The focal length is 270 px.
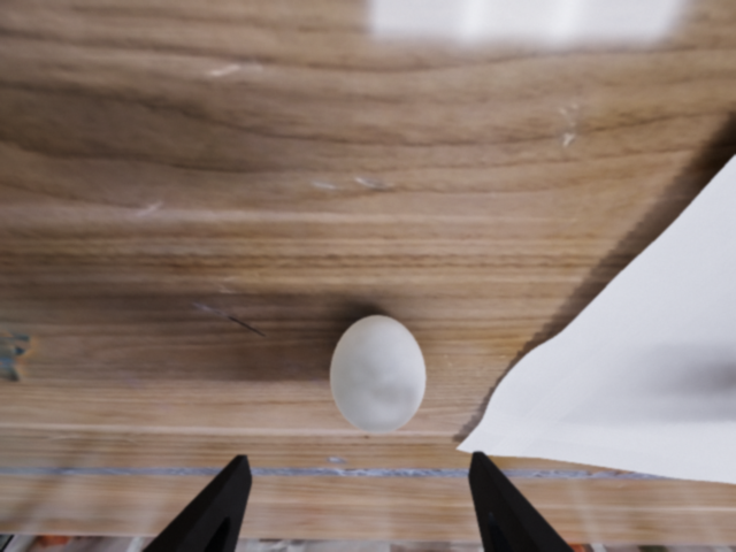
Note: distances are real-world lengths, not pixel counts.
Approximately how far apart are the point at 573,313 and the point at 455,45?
12.8 centimetres

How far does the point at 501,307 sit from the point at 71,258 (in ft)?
0.643

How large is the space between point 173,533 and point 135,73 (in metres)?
0.122

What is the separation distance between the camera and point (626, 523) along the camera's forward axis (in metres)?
0.349

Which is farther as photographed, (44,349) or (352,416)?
(44,349)

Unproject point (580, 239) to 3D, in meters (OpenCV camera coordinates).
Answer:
(0.087, -0.015, 0.112)

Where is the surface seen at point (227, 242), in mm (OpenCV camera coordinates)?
(-58, -14, 113)

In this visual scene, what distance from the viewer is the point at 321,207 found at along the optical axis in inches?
4.11

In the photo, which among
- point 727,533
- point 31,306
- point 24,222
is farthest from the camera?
point 727,533

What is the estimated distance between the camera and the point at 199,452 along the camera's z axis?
23.4 centimetres

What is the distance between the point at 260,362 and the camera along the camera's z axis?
161 mm

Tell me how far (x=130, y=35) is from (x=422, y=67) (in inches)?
3.22

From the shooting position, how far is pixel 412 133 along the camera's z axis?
0.293 ft

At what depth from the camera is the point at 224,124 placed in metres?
0.088

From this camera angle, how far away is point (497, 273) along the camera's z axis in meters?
0.122

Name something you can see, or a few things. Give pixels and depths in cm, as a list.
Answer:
- white egg (365, 366): 10.7 cm

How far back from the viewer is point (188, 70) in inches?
3.15

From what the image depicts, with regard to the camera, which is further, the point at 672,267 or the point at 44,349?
the point at 44,349
